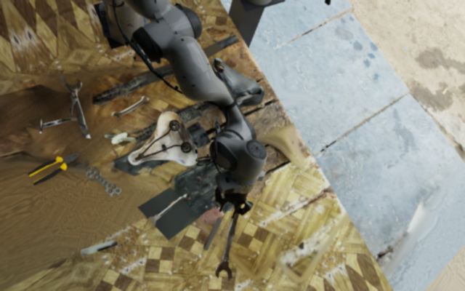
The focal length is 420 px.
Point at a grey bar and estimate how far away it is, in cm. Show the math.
Position in the image: (216, 225)
Edges: (204, 250), (220, 218)
Span in the image = sqrt((220 - 204)^2 + (250 - 218)^2) = 36 px
Physical span ≈ 12.7 cm
Distance from the camera = focal length * physical span / span in the image = 420 * 12.7 / 36 = 148.2 cm
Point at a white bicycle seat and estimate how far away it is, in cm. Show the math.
Position in the image: (175, 139)
Edges: (162, 159), (164, 112)
Span in the image = sqrt((164 - 162)^2 + (159 - 112)^2) = 47 px
Physical span ≈ 18.7 cm
Distance from the camera = focal length * physical span / span in the image = 420 * 18.7 / 47 = 167.1 cm
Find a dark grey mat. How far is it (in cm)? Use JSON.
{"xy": [180, 217], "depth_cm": 155.9}
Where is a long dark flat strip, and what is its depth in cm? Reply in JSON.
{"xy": [140, 79], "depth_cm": 168.7}
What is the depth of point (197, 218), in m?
1.568
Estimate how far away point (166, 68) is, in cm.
172.0
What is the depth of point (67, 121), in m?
1.577
